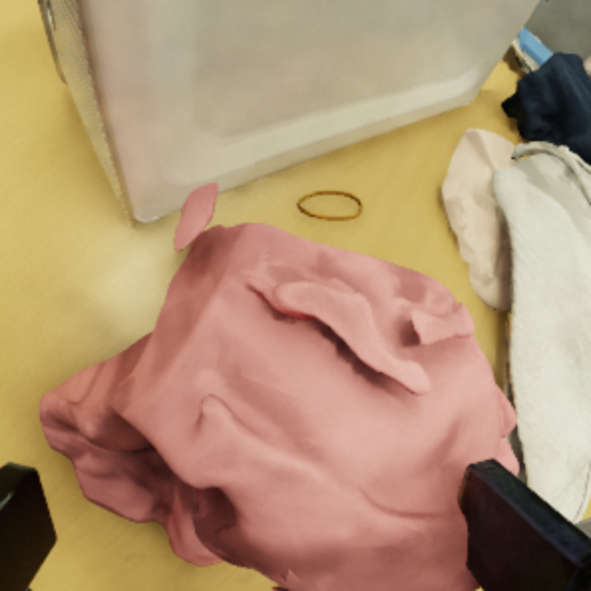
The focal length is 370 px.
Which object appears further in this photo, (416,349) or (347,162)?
(347,162)

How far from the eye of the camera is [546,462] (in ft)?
0.569

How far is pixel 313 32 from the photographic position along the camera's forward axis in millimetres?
144

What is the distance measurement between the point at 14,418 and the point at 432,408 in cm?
19.2

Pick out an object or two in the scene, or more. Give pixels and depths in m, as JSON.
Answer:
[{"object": "pale pink shirt", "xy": [490, 265], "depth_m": 0.243}, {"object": "pink cloth", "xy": [349, 404], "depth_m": 0.072}]

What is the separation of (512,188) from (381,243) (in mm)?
129

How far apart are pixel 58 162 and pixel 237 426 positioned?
236 mm

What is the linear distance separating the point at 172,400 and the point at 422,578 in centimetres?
6.4

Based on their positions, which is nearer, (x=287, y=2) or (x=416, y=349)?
(x=416, y=349)

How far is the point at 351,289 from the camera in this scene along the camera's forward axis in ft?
0.301

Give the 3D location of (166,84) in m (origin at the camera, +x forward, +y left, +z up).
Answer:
(0.120, 0.049, 0.081)

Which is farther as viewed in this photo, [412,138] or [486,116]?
[486,116]

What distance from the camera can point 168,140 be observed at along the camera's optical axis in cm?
15.0

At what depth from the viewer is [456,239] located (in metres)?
0.254

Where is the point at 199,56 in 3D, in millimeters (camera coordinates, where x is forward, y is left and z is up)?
(119, 36, 93)

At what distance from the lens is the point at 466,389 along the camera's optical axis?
0.088 metres

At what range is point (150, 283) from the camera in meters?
0.192

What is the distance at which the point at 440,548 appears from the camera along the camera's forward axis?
0.058 meters
